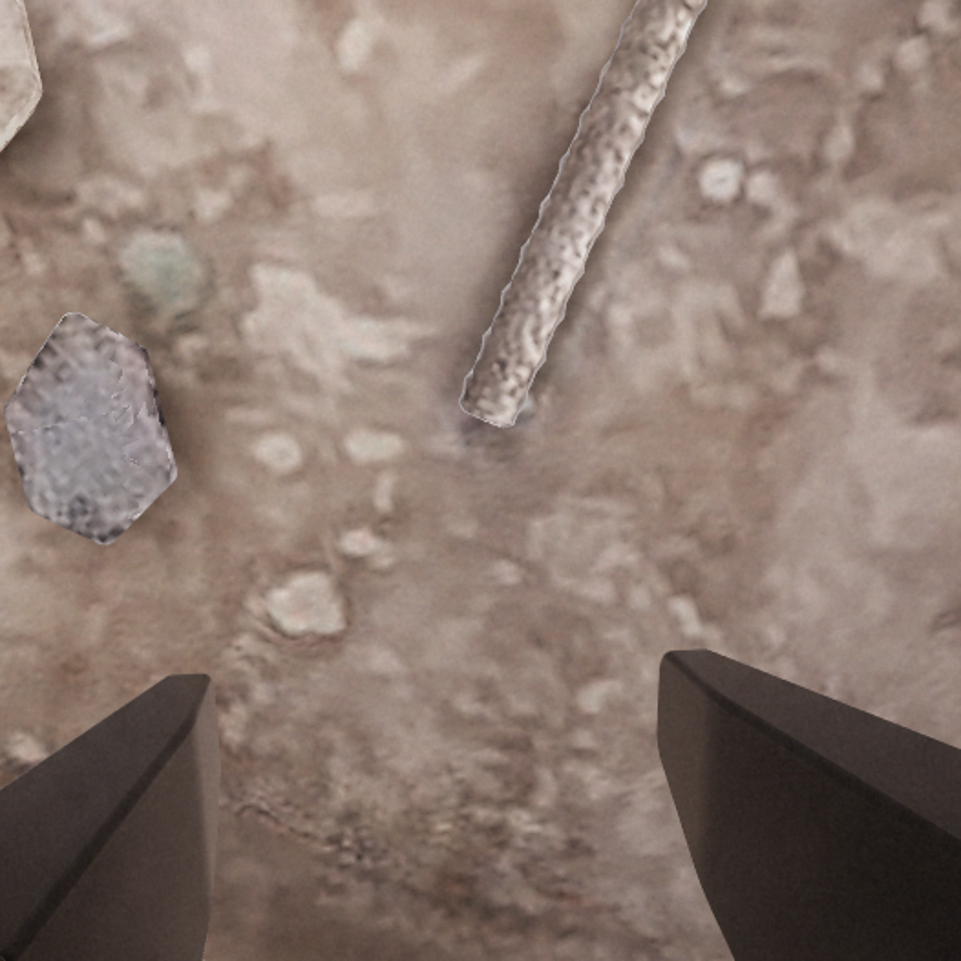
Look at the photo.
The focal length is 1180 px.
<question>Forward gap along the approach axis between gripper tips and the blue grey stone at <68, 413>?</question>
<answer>about 69 mm</answer>
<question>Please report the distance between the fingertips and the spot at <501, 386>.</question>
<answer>about 67 mm</answer>
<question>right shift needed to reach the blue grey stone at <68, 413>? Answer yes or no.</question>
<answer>no</answer>
